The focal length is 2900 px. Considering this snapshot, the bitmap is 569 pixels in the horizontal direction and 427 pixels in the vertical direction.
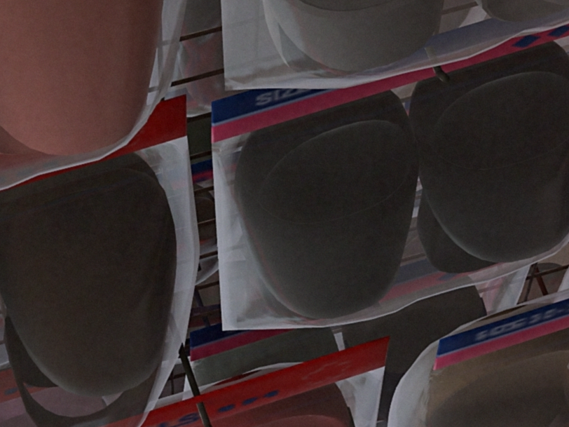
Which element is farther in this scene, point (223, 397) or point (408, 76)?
point (223, 397)

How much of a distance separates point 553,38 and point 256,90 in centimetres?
16.2

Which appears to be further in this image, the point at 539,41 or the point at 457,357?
the point at 457,357

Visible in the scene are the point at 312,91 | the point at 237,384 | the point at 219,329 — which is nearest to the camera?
the point at 312,91

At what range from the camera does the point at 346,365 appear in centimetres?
161.0

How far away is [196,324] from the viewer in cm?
205.3

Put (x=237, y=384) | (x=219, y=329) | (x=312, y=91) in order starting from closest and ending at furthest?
(x=312, y=91)
(x=237, y=384)
(x=219, y=329)

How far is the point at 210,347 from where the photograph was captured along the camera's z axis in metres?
1.706

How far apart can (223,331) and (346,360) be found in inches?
4.42

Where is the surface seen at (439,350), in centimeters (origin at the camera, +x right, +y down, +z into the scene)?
(8.6, 7.6, 160.6)

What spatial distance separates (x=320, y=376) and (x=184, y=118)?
10.56 inches

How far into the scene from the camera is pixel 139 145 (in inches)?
55.19

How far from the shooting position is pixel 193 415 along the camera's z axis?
159.9 cm

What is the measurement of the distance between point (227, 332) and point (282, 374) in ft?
0.368

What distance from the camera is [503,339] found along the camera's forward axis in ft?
5.335

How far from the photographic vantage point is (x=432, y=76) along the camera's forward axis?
1.426 meters

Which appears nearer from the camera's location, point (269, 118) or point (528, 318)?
point (269, 118)

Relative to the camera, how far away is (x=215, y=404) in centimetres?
159.6

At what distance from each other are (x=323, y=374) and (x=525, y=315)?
117 mm

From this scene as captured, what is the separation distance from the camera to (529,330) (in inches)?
64.05

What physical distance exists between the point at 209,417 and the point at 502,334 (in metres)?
0.170

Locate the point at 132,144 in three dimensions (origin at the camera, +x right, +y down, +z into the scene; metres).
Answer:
(-0.073, -0.033, 1.398)

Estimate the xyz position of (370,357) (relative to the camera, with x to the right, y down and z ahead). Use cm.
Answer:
(4.8, 8.0, 161.2)
